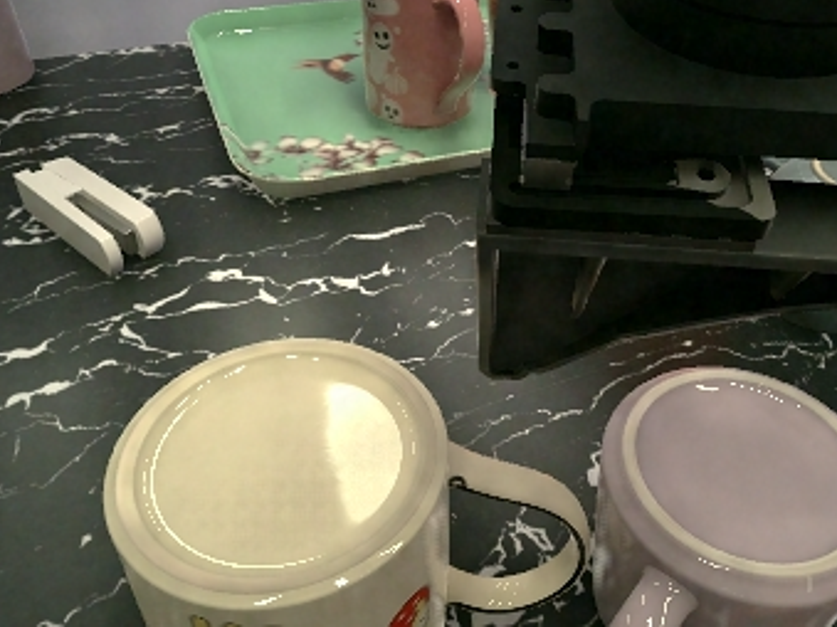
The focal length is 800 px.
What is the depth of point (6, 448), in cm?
37.3
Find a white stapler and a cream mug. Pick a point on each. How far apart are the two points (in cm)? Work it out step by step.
White stapler: pixel (85, 213), depth ≈ 48.9 cm
Cream mug: pixel (267, 438), depth ≈ 25.5 cm
Gap in the image plane ≈ 20.4 cm
Depth gap = 48.9 - 25.5 = 23.4 cm
Straight-line distance = sqrt(gap in the image plane^2 + depth gap^2) = sqrt(20.4^2 + 23.4^2) = 31.0 cm
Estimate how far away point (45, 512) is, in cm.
34.8
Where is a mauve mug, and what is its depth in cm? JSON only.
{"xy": [759, 529], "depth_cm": 26.9}
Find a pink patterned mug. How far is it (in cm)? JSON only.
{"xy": [443, 11], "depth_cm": 56.1}
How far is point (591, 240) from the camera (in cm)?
14.5
